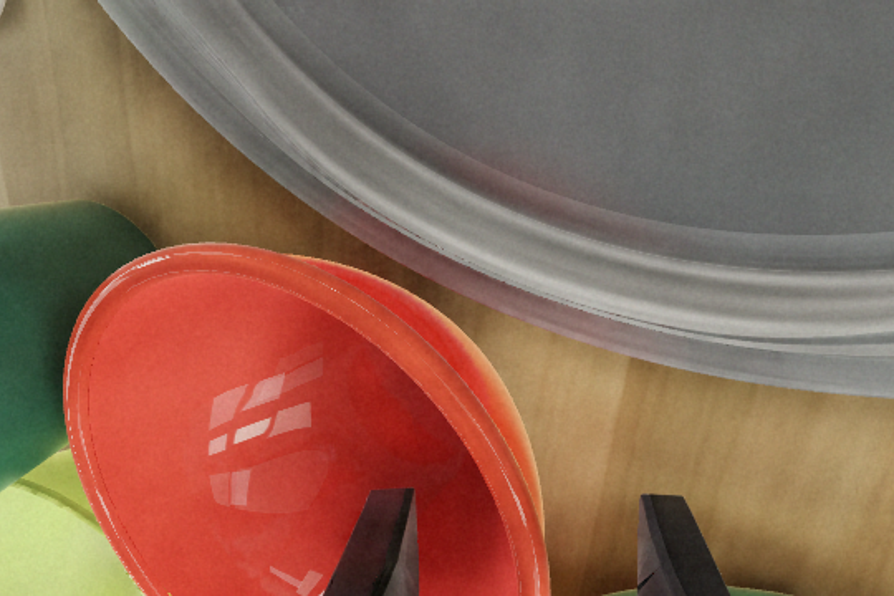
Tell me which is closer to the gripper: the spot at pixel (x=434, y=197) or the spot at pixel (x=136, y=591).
The spot at pixel (x=434, y=197)

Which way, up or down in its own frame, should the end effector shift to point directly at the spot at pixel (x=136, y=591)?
Down

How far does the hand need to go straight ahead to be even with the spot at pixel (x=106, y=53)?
About 8.2 centimeters

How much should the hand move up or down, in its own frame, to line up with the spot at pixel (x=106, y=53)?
Up 8.8 centimeters

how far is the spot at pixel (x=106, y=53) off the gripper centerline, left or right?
Left 10.8 centimeters

